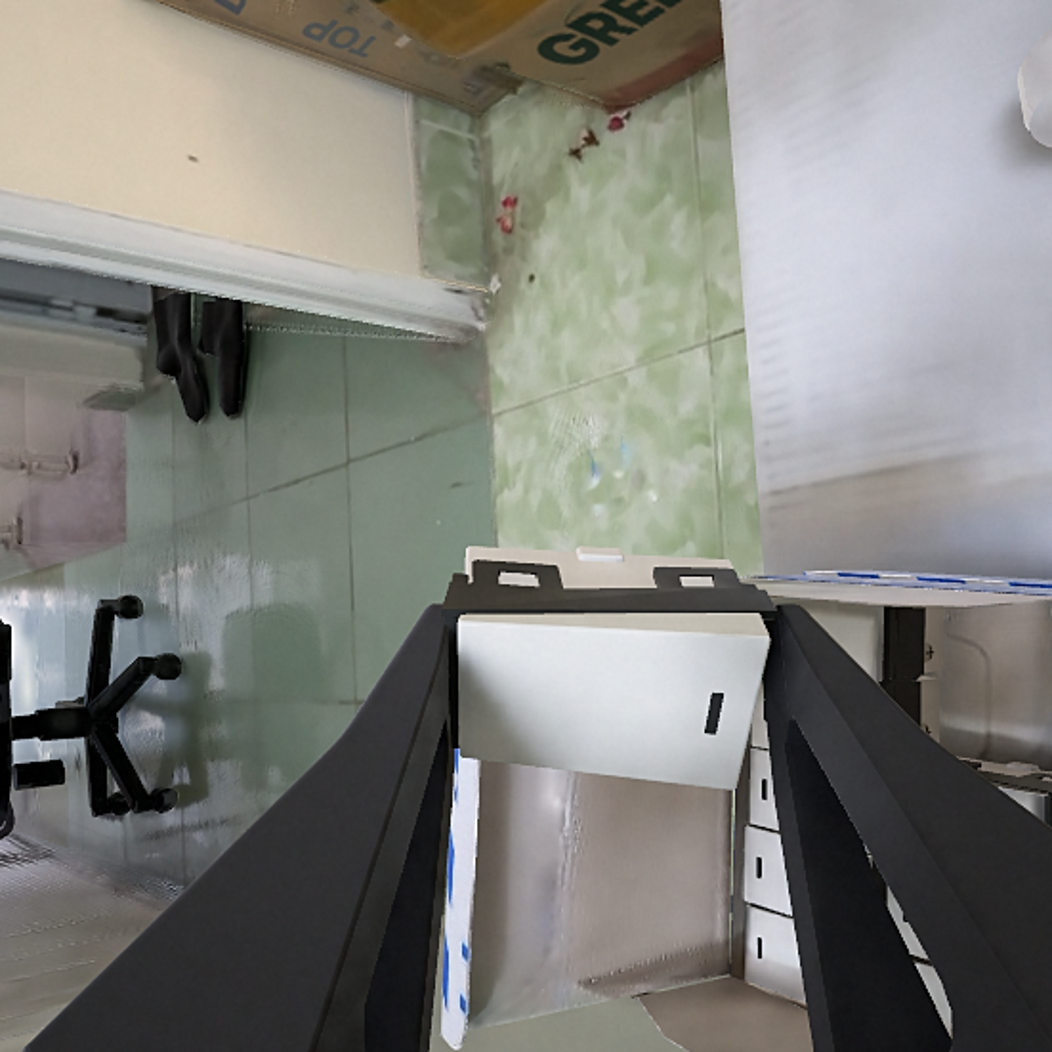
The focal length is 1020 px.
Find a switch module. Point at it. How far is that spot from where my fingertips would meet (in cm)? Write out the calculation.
Where the fingertips would meet: pixel (611, 635), depth ≈ 13.7 cm
Switch module: pixel (657, 631), depth ≈ 12.1 cm
Forward = object depth - fingertip depth = 12.1 - 13.7 = -1.6 cm
Right of the fingertips ≈ 0.4 cm
Down from the fingertips ≈ -0.2 cm
Straight-line distance = √(forward² + right² + down²) = √((-1.6)² + 0.4² + (-0.2)²) = 1.7 cm
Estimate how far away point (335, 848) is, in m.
0.09
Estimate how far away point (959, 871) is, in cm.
8.2
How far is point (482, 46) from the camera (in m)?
1.02
